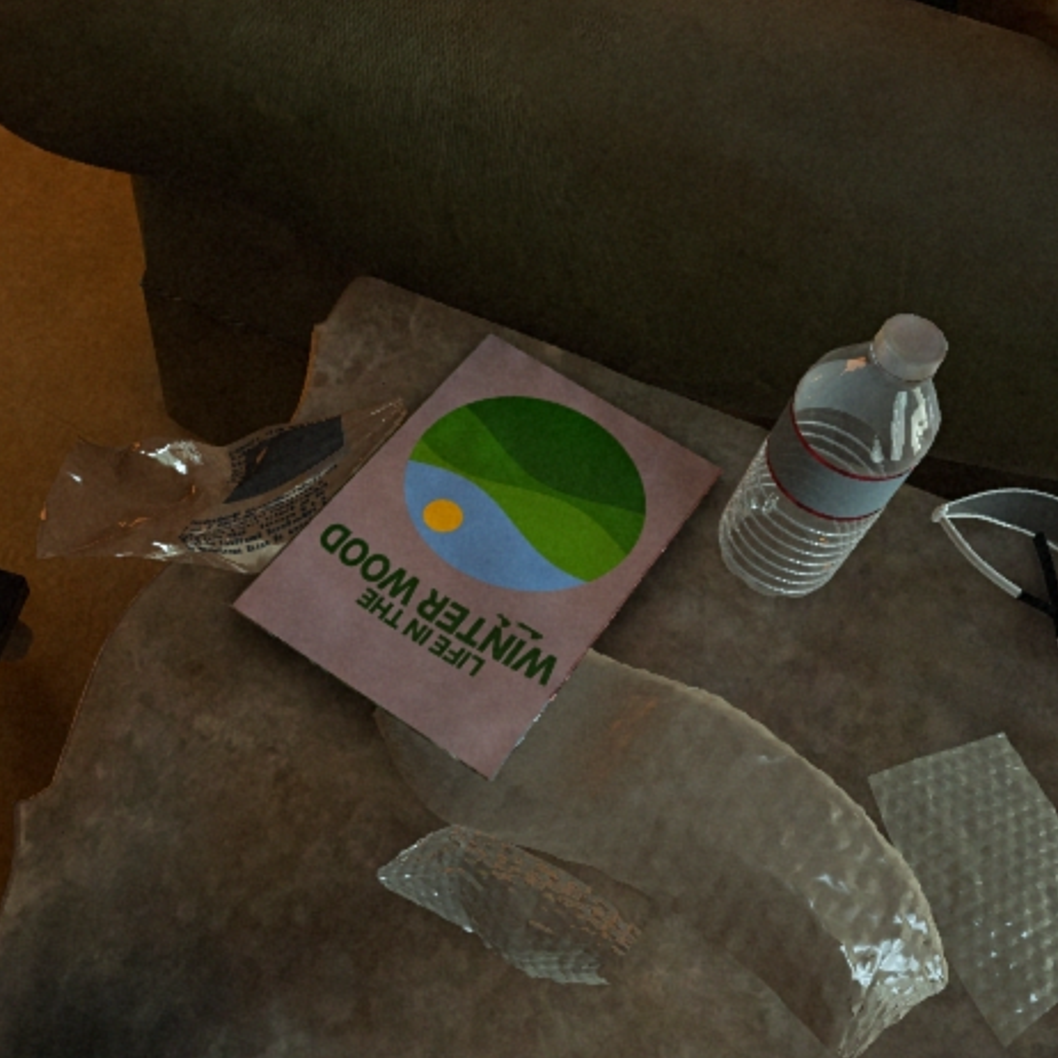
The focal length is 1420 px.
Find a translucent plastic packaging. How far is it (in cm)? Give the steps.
Position in the image: (601, 802)
Edges: (636, 888), (741, 711)
Apparent span = sqrt((741 - 636)**2 + (888 - 711)**2) = 206 px
Physical span ~ 9.4 cm
Depth = focal length * physical span / apparent span = 1420 * 9.4 / 206 = 64.8 cm
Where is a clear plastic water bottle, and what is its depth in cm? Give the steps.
Position in the image: (825, 456)
Edges: (766, 437), (882, 510)
Apparent span = sqrt((882 - 766)**2 + (510 - 437)**2) = 137 px
Physical span ~ 6.2 cm
Depth = focal length * physical span / apparent span = 1420 * 6.2 / 137 = 64.3 cm
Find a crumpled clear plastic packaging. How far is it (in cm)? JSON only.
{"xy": [120, 484], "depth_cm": 72.8}
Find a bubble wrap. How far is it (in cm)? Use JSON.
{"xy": [546, 914], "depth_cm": 60.4}
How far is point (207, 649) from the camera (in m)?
0.702
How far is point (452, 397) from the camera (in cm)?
78.3
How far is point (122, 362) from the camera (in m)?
1.445
